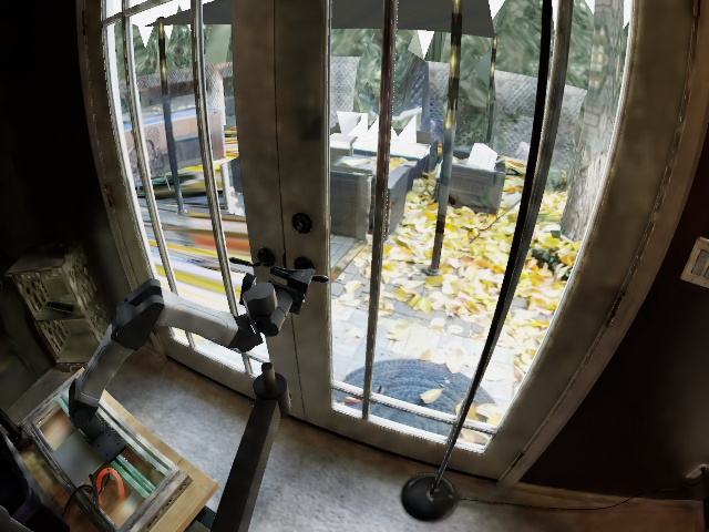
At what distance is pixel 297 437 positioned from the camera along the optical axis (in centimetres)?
148.8

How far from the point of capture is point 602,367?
799mm

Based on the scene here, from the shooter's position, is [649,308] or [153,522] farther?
[649,308]

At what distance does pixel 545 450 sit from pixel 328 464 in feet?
2.912

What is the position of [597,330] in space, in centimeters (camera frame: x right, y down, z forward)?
(63.4, 16.9, 77.7)

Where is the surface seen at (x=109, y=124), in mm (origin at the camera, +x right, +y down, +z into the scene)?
(-942, -543, 1078)

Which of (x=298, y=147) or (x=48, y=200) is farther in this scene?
(x=48, y=200)

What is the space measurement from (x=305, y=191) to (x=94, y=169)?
1095 millimetres

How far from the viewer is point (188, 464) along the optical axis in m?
0.687

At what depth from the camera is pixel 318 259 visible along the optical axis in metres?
1.007

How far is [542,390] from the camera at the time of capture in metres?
0.942

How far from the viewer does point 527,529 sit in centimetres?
107.0

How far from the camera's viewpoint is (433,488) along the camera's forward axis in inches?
46.05

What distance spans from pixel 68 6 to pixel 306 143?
1311 millimetres

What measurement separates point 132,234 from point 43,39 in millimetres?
1125

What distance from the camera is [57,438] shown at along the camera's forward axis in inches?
25.79

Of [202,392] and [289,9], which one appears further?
[202,392]

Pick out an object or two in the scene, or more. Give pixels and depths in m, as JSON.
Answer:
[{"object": "shelf", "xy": [54, 264], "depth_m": 1.298}, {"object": "floor lamp", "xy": [423, 501], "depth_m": 1.189}]
